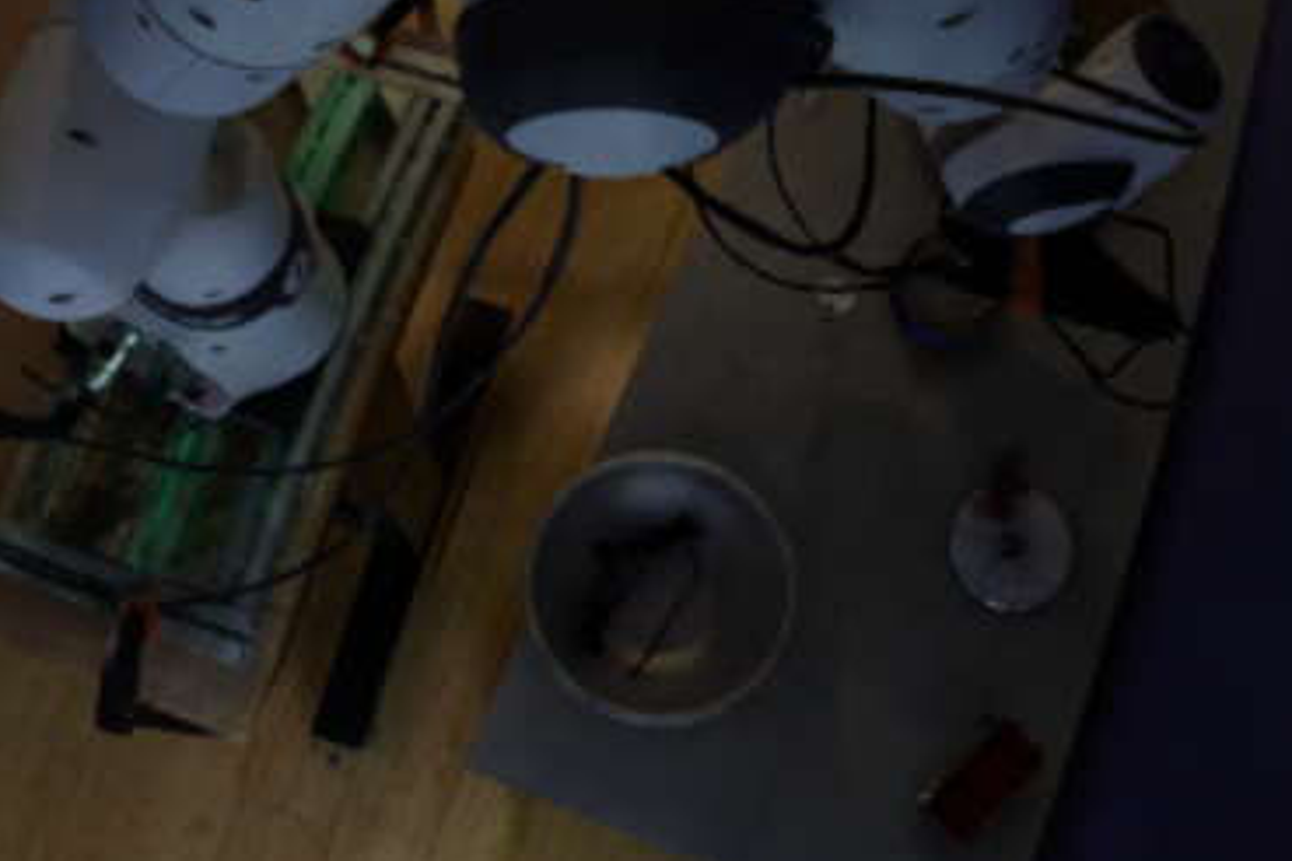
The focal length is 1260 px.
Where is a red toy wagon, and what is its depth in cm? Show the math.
Pixel: (957, 806)
Edge pixels: (930, 818), (1018, 724)
Apparent size = √((1018 − 930)² + (818 − 724)²) = 129 px
Actual size ≈ 10.0 cm
Depth = focal length × actual size / apparent size = 1260 × 10.0 / 129 = 97.7 cm
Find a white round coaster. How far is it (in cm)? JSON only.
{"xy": [1010, 558], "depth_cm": 101.0}
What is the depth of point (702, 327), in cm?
101.2
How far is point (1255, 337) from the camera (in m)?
0.978
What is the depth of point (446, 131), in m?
0.944
